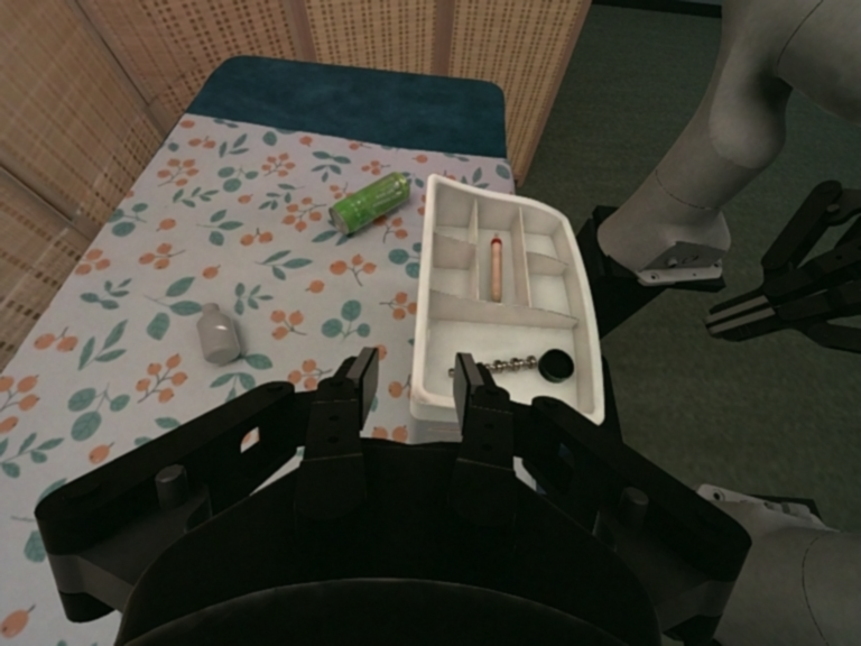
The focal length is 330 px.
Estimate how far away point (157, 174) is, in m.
0.634
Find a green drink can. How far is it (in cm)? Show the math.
Pixel: (380, 201)
Opposite edges: (333, 223), (407, 182)
Apparent size = sqrt((407 - 333)^2 + (223 - 182)^2) = 85 px
Physical size: about 15.4 cm
Distance = focal length * physical size / apparent size = 330 * 15.4 / 85 = 59.8 cm
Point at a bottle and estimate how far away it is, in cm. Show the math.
Pixel: (220, 325)
Opposite edges: (208, 302), (224, 363)
Apparent size = sqrt((224 - 208)^2 + (363 - 302)^2) = 63 px
Physical size: about 9.4 cm
Distance = focal length * physical size / apparent size = 330 * 9.4 / 63 = 49.2 cm
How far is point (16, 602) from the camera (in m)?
0.346
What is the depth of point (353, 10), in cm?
100.4
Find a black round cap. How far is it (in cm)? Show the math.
Pixel: (559, 366)
Opposite edges: (543, 354), (568, 378)
Apparent size = sqrt((568 - 543)^2 + (378 - 354)^2) = 35 px
Physical size: about 3.0 cm
Distance = focal length * physical size / apparent size = 330 * 3.0 / 35 = 28.3 cm
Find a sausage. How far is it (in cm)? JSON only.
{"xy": [497, 284], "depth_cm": 31.2}
